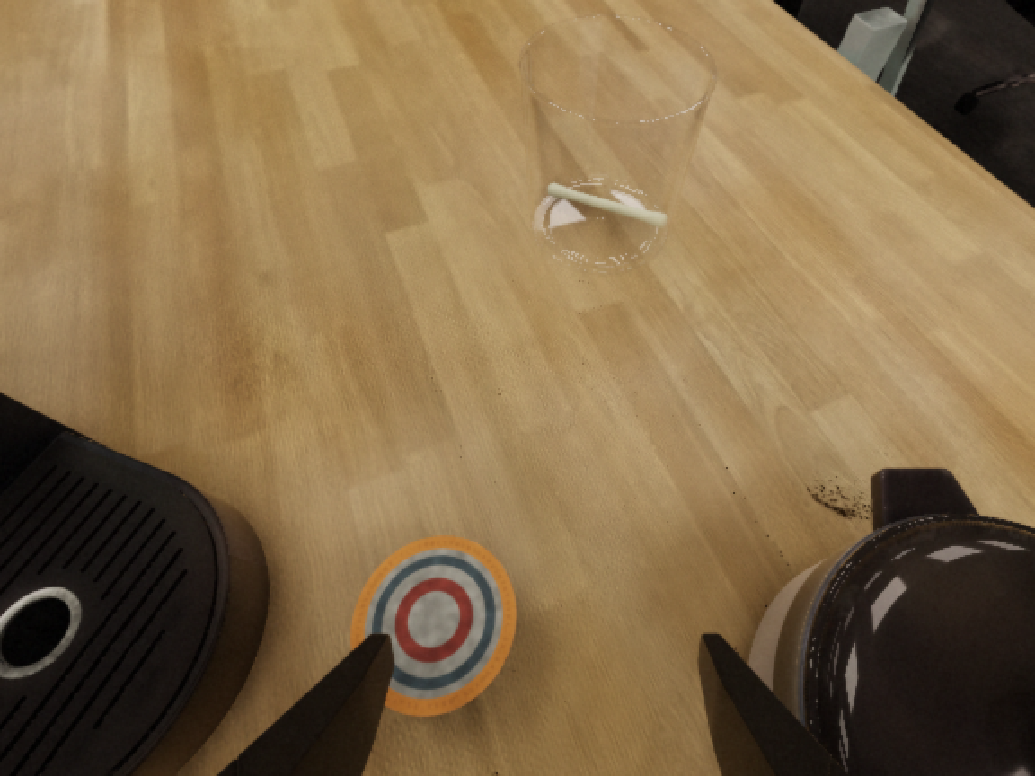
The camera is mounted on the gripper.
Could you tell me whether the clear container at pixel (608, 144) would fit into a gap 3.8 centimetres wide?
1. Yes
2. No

2.

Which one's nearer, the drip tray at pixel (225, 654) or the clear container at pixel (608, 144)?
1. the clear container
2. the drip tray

2.

